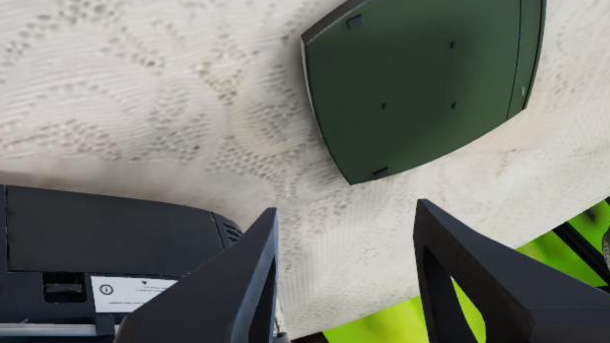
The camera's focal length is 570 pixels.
Query: Can you tell how far the black battery cover at pixel [86, 240] is from the camera? (Unit: cm)
Result: 27.5
Query: Compare pixel [292, 325] with the dark flat panel at pixel [367, 77]: which one is closer to the camera?
Result: dark flat panel at pixel [367, 77]
Query: For pixel [128, 307] and pixel [405, 240], whose distance to the camera is larger?
Result: pixel [405, 240]
Query: I need to know which is nearer the camera, pixel [57, 274] or pixel [447, 236].
Result: pixel [447, 236]
Query: Let me know the depth of pixel [116, 257]. (Unit: cm)
Result: 27.7
Query: From the camera, how far is pixel [24, 287]? (Unit: cm)
Result: 24.1
